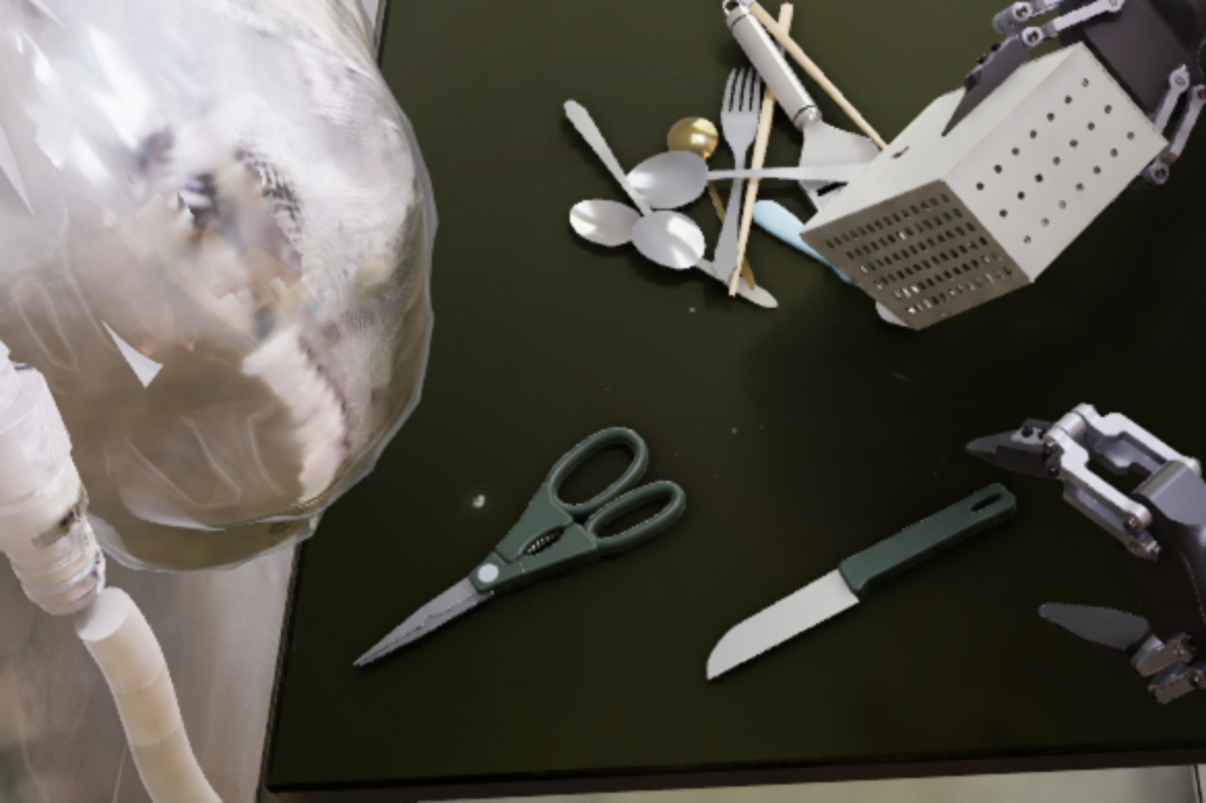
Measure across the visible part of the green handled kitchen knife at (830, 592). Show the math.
Physical span ≈ 17.6 cm
Endpoints: (708, 661), (1009, 493)
Span in the image = √((1009 − 708)² + (661 − 493)²) = 345 px
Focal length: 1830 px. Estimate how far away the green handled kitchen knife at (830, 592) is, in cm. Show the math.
Distance = focal length × physical span ÷ span in the image = 1830 × 17.6 ÷ 345 = 93.4 cm
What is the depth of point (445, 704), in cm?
93.2
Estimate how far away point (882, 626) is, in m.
0.916
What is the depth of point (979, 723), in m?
0.877
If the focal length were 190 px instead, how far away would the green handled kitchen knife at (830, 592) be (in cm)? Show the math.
Distance = focal length × physical span ÷ span in the image = 190 × 17.6 ÷ 345 = 9.7 cm
